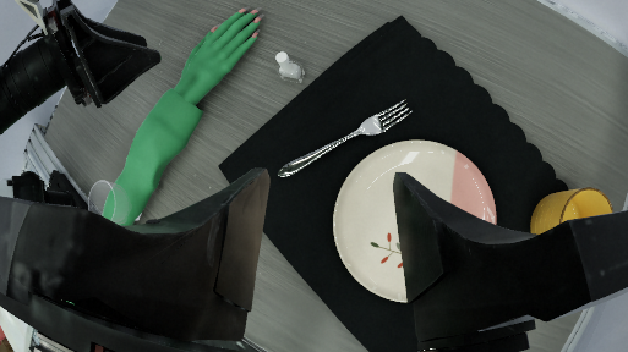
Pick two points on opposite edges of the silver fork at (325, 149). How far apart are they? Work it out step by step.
Physical span ≈ 19.9 cm
Edges: (278, 173), (409, 107)
Span in pixels = √((409 - 278)² + (173 - 107)²) = 147 px
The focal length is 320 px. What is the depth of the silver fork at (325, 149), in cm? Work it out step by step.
Depth = focal length × physical span / span in pixels = 320 × 19.9 / 147 = 43.3 cm
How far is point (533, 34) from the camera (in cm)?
43.5
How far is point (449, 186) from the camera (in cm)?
39.0
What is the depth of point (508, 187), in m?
0.385
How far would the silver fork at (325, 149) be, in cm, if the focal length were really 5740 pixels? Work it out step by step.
Depth = focal length × physical span / span in pixels = 5740 × 19.9 / 147 = 777.0 cm
